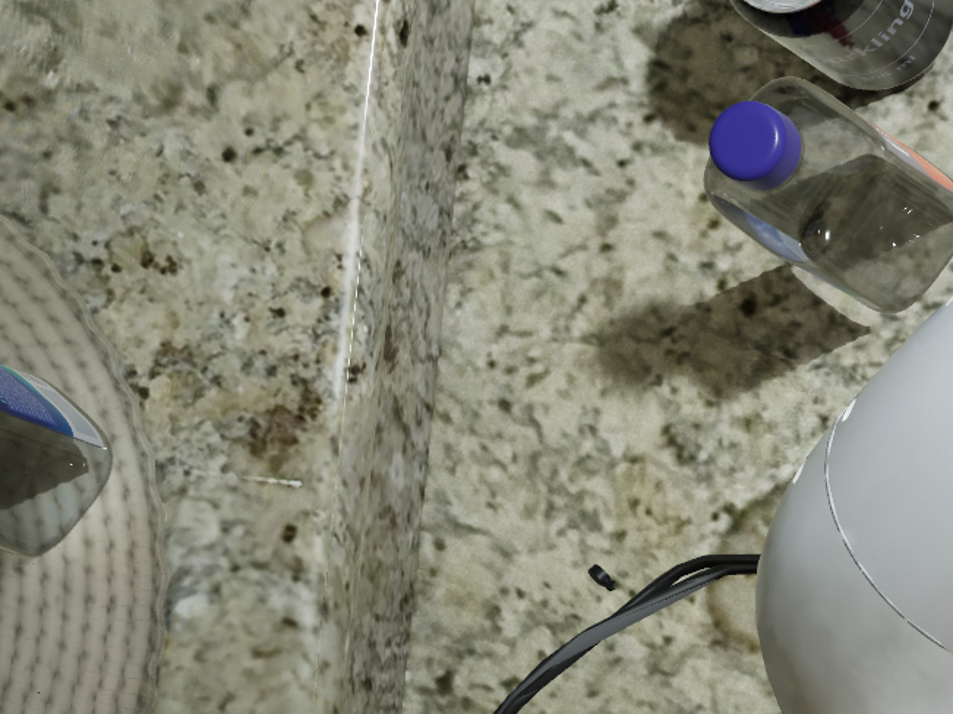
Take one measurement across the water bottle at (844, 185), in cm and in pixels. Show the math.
Real span ≈ 6.4 cm
Opposite edges: (792, 264), (882, 130)
Apparent span = sqrt((882 - 792)^2 + (264 - 130)^2) = 161 px
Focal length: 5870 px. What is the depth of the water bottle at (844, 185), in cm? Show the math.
Distance from the camera = focal length * real span / apparent span = 5870 * 6.4 / 161 = 233.3 cm
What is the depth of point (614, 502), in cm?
235.9
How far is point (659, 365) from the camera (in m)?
2.36
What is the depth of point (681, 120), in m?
2.38
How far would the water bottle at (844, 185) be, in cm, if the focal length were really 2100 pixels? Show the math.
Distance from the camera = focal length * real span / apparent span = 2100 * 6.4 / 161 = 83.5 cm
